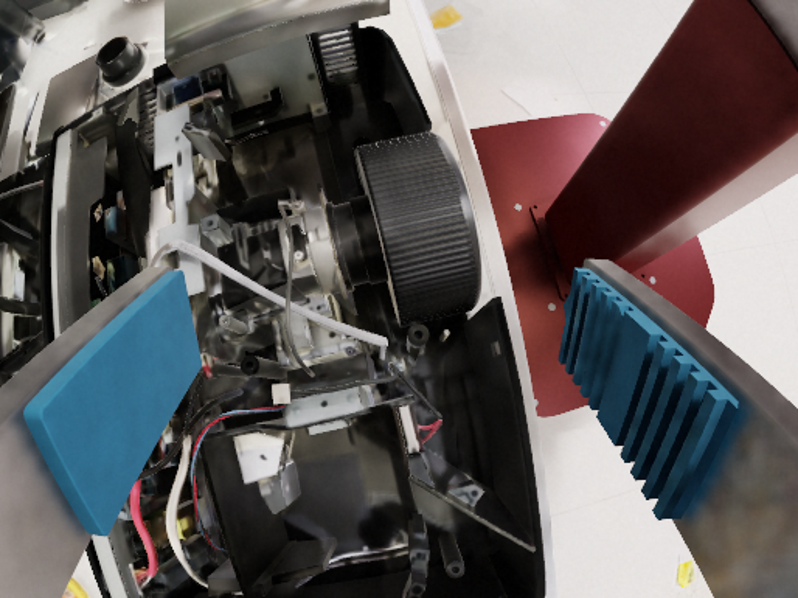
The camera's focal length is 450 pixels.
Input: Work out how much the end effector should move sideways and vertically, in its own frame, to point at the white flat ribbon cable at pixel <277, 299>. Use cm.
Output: 4.3 centimetres to the left, 3.9 centimetres down.
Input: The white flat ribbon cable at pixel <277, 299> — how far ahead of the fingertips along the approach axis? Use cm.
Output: 10.4 centimetres.
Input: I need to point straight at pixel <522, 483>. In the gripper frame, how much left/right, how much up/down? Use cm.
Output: 6.6 centimetres to the right, 10.7 centimetres down.
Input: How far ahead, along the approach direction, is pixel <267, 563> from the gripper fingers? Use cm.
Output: 5.5 centimetres.
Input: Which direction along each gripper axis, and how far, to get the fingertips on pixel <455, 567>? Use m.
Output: 0.040 metres to the right, 0.154 metres down, 0.045 metres forward.
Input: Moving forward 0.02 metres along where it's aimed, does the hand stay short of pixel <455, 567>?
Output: Yes.
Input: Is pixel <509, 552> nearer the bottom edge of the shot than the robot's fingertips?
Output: Yes.
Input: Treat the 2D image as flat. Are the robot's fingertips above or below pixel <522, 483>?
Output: Above.
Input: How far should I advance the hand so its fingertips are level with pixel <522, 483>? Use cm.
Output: 5.7 centimetres.
